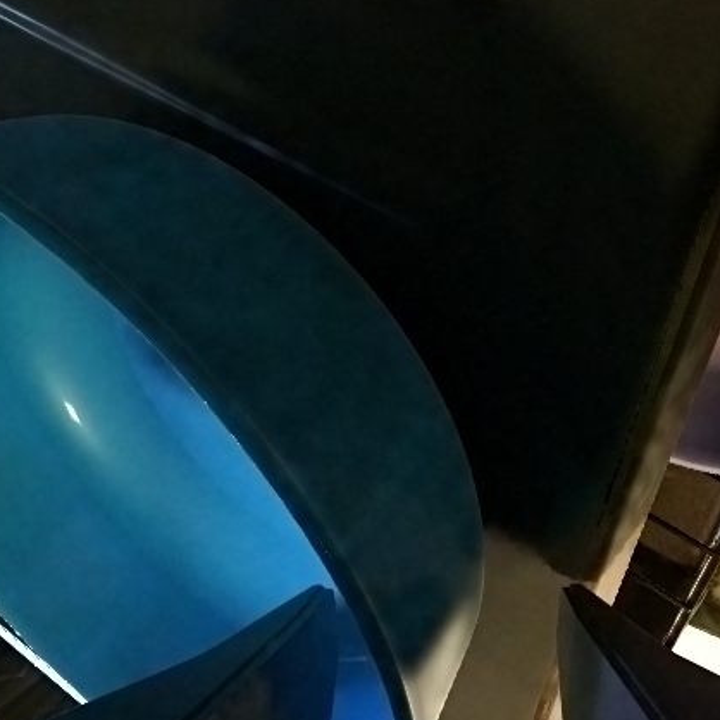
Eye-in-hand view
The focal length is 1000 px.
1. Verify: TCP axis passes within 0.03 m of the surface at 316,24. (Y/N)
N
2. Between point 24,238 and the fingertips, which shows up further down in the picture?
The fingertips are further down in the picture.
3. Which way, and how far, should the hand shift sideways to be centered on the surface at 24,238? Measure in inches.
Close to 2.7 in to the left.
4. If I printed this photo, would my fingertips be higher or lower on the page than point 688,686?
The fingertips are higher in the photo.
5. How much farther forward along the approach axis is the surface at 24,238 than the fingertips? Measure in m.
I'd say 0.059 m.
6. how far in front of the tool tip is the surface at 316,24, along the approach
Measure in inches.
About 1.3 in along the axis.
